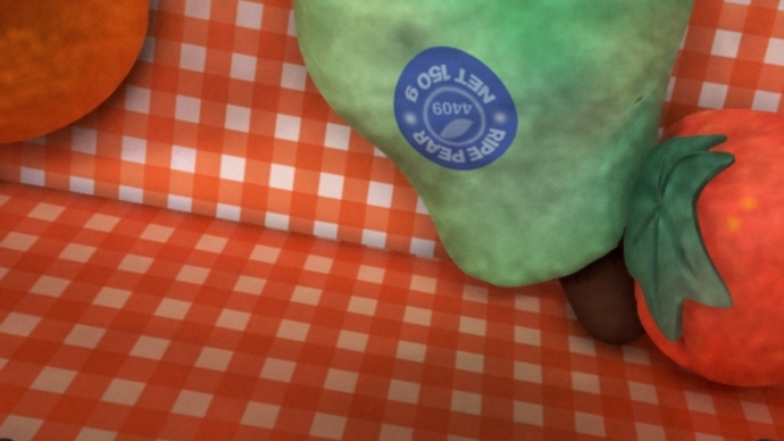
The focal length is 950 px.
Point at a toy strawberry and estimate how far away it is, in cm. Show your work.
Pixel: (735, 240)
Endpoints: (748, 109), (748, 386)
Size in the image = 386 − 109 = 277 px
True size ≈ 4.9 cm
Depth = focal length × true size / size in the image = 950 × 4.9 / 277 = 16.8 cm
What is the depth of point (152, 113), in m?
0.201
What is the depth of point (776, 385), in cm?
18.5
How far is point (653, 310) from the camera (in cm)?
16.8
